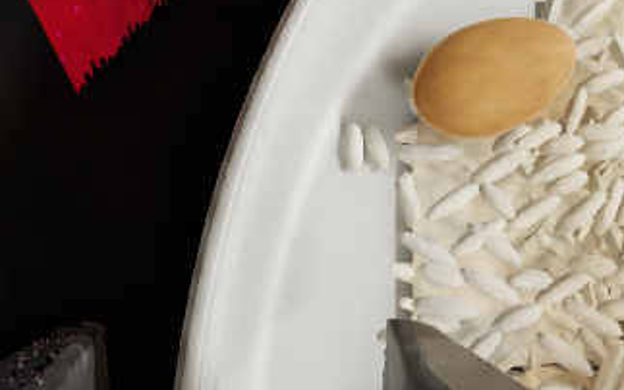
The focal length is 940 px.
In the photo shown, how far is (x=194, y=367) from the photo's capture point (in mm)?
74

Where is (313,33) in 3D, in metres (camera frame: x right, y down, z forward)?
(0.000, -0.016, 0.090)

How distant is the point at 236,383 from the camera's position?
0.309ft

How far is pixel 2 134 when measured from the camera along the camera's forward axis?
0.303ft

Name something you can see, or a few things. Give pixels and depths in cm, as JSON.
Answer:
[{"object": "nutshell", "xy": [493, 95], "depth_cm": 10.0}]

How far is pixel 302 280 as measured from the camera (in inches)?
3.92

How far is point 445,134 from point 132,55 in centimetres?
3.5

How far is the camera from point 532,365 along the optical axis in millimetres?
105

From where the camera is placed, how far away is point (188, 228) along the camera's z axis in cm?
9.9

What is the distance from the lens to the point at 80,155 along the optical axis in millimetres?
95

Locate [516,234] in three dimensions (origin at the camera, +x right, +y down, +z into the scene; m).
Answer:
(0.023, 0.004, 0.106)

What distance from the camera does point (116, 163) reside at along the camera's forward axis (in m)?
0.10
